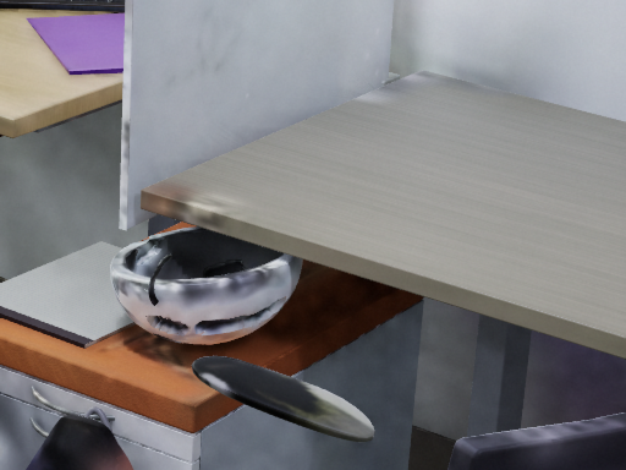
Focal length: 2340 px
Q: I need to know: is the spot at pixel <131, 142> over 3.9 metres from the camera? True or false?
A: false
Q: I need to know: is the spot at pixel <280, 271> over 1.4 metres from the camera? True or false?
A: true
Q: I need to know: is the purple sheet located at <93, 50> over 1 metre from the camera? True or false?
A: true
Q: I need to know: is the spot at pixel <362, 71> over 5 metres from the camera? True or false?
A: false
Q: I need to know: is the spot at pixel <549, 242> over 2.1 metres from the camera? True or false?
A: true
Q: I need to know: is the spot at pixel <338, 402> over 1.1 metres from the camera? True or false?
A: true
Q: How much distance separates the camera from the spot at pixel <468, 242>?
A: Around 3.01 metres.
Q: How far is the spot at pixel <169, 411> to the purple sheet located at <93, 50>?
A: Looks like 0.76 metres.
